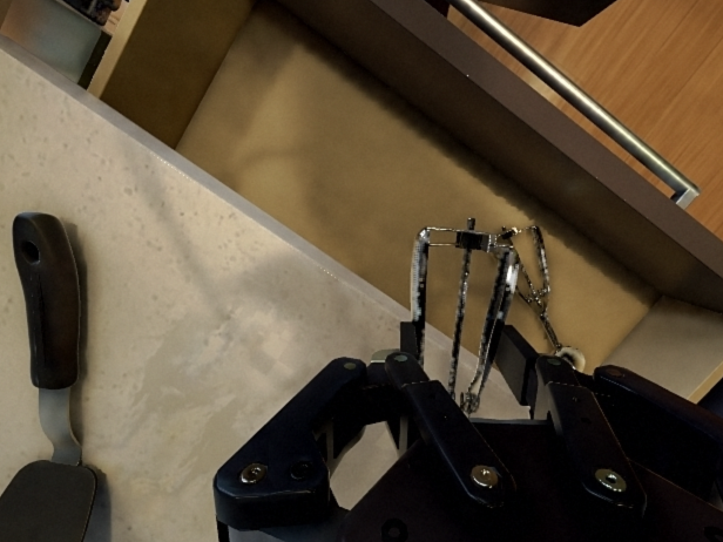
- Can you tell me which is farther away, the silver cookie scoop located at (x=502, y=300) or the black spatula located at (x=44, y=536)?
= black spatula
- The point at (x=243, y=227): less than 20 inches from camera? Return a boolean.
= true
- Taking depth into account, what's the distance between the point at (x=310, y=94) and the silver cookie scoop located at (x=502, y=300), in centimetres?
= 34.3
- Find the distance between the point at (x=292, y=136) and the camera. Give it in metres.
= 0.388
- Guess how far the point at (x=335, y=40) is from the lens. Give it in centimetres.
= 35.2
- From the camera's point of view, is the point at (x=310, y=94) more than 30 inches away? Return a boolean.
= false
